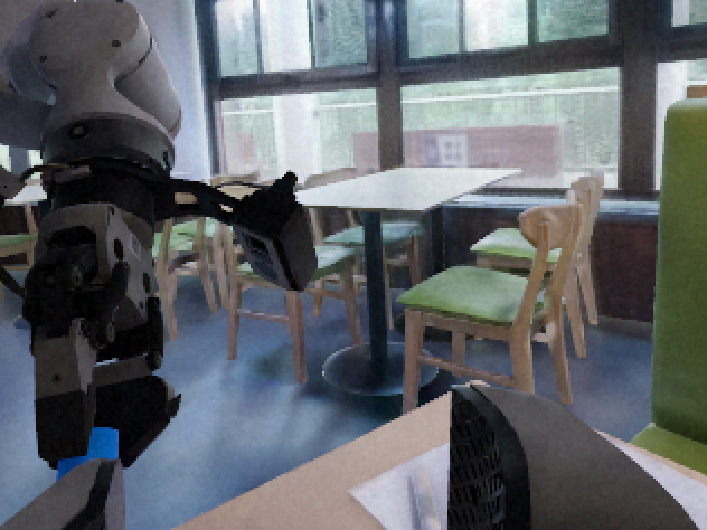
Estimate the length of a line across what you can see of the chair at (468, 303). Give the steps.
Actual span: about 52.6 cm
Endpoints: (407, 307), (561, 298)
Span in pixels = sqrt((561 - 407)^2 + (307 - 298)^2) = 154 px
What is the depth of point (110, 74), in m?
0.345
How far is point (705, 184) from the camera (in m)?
0.901
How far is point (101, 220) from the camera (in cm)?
28.5
